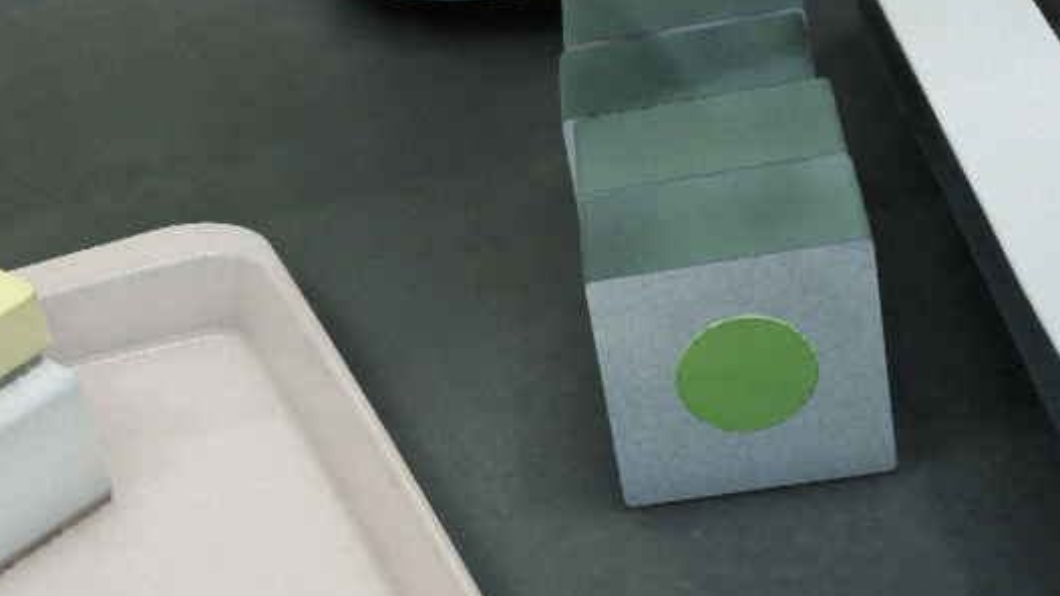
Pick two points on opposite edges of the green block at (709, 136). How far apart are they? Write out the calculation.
True span: about 3.6 cm
Edge pixels: (575, 160), (838, 115)
Span in pixels = sqrt((838 - 575)^2 + (160 - 115)^2) = 267 px
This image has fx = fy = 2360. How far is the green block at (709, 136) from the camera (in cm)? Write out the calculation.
Depth = focal length * true span / span in pixels = 2360 * 3.6 / 267 = 31.8 cm
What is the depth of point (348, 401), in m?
0.335
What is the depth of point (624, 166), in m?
0.323
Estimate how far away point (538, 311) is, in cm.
36.8
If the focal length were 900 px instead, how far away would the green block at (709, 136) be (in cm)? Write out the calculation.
Depth = focal length * true span / span in pixels = 900 * 3.6 / 267 = 12.1 cm
